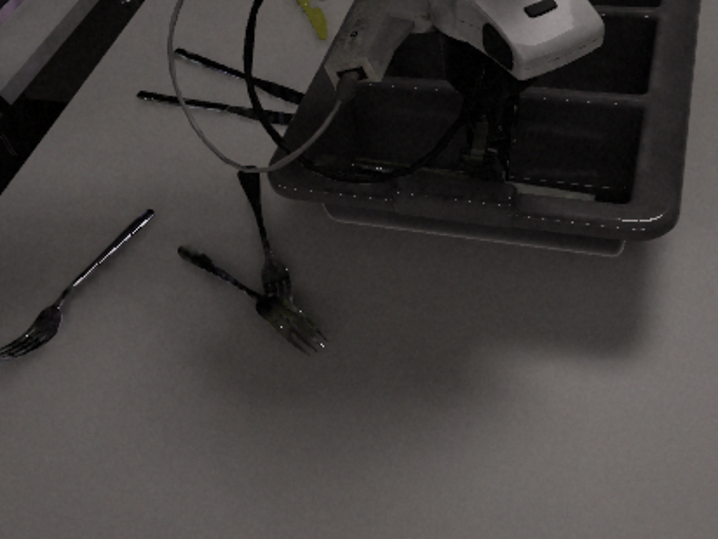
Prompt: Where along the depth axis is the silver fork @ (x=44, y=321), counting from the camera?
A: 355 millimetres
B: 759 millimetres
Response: B

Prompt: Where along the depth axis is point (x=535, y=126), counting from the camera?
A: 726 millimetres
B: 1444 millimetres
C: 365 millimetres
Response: A

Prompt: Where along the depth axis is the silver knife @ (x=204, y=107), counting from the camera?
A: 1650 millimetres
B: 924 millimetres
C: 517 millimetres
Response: B

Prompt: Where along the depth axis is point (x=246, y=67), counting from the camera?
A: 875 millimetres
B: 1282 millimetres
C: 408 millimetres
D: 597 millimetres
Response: D

